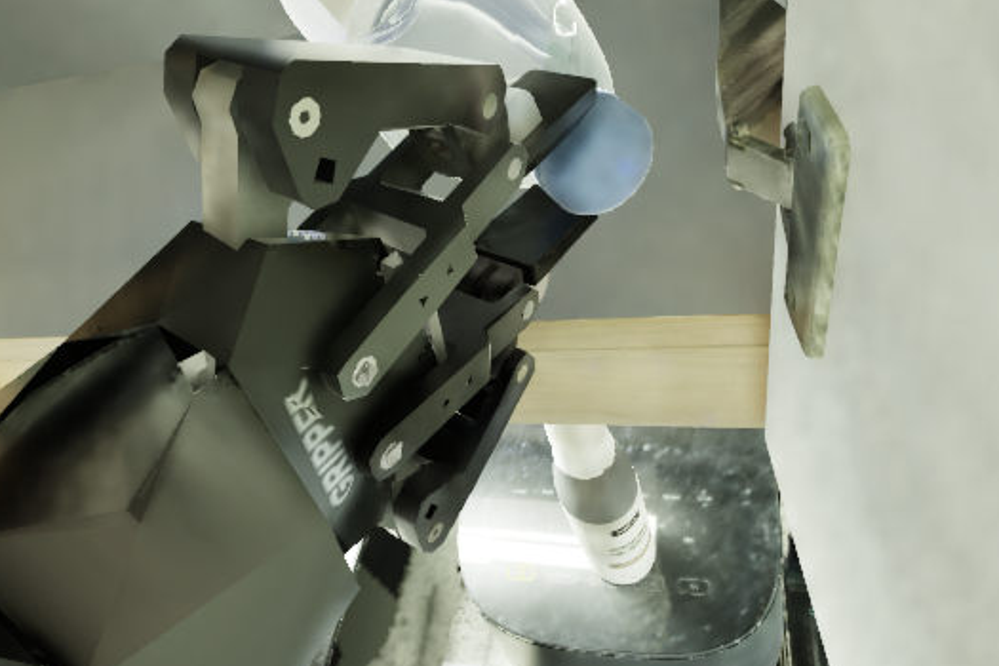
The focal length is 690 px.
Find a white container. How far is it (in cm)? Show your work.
Pixel: (611, 482)
Opposite edges: (565, 511), (641, 491)
Size in the image = sqrt((641 - 565)^2 + (511 - 491)^2) = 79 px
Actual size: about 5.1 cm
Depth = focal length * actual size / size in the image = 690 * 5.1 / 79 = 44.5 cm
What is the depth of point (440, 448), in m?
0.191
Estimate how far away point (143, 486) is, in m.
0.093
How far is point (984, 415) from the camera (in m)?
0.085
